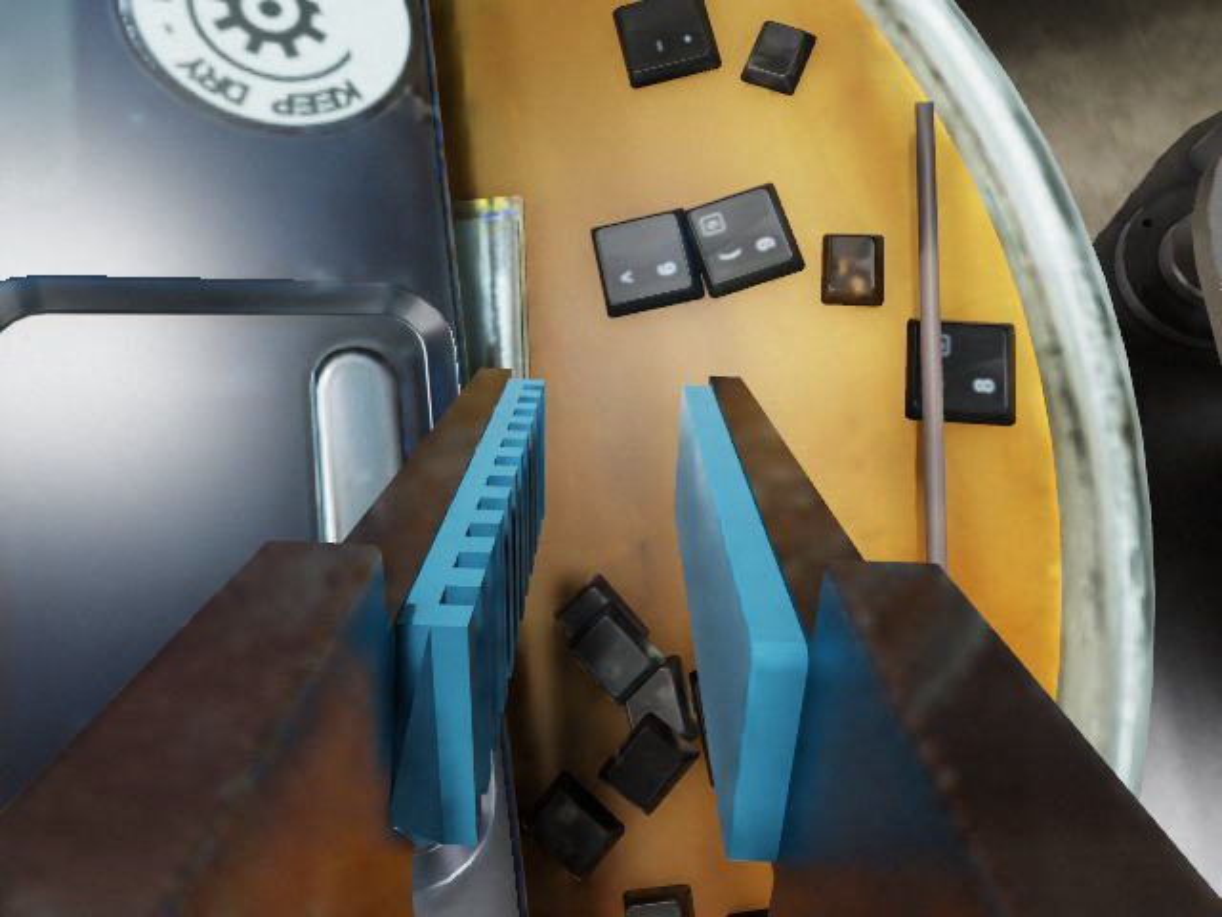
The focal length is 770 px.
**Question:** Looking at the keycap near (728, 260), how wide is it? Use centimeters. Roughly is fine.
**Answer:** From the image, the width of the keycap near (728, 260) is estimated at 2cm.

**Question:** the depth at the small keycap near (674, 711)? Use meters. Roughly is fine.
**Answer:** Along the camera's viewing axis, the small keycap near (674, 711) is 0.12m out.

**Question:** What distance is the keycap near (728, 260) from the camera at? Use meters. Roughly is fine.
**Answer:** In camera coordinates, the keycap near (728, 260) has a depth of 0.14m.

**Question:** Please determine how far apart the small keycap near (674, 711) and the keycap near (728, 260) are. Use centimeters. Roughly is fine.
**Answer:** The small keycap near (674, 711) and the keycap near (728, 260) sit about 8cm from each other.

